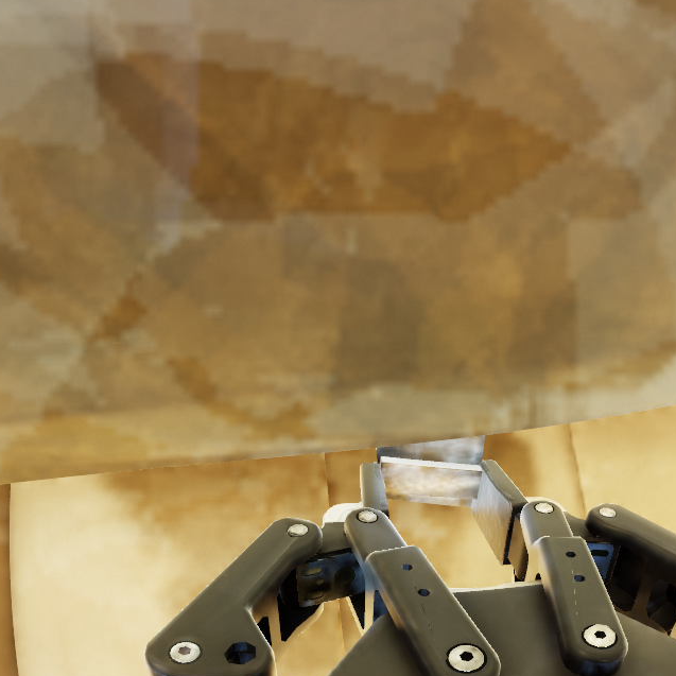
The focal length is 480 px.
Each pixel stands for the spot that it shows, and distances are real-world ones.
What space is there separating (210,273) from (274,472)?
5.73 inches

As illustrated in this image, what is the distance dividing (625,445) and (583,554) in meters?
0.132

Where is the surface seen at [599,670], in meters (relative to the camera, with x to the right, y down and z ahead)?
(0.043, 0.053, 0.056)

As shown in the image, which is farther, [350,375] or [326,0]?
[350,375]

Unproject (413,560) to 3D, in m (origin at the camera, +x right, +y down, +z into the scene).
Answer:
(0.015, 0.046, 0.090)

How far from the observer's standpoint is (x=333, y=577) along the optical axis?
0.109m

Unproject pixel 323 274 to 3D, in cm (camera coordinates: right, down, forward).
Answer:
(-0.2, -1.0, 7.1)

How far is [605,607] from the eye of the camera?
6.8 cm

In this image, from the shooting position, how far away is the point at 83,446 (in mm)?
114

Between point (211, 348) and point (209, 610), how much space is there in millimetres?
50

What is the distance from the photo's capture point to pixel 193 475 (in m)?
0.200

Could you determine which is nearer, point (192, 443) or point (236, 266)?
point (236, 266)

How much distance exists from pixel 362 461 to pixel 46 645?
18.3 centimetres

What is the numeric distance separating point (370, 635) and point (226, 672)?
0.029m

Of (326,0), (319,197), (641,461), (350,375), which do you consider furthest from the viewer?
(641,461)

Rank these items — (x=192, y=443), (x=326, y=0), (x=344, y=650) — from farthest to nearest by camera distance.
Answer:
(x=344, y=650) > (x=192, y=443) > (x=326, y=0)

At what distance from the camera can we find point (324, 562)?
108 mm

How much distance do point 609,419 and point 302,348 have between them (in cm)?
17.7

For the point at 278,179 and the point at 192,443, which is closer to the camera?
the point at 278,179

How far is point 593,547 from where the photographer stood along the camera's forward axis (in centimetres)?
10.7

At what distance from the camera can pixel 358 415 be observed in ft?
0.350

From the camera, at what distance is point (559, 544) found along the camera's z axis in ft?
0.299

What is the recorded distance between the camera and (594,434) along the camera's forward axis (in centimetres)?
19.5
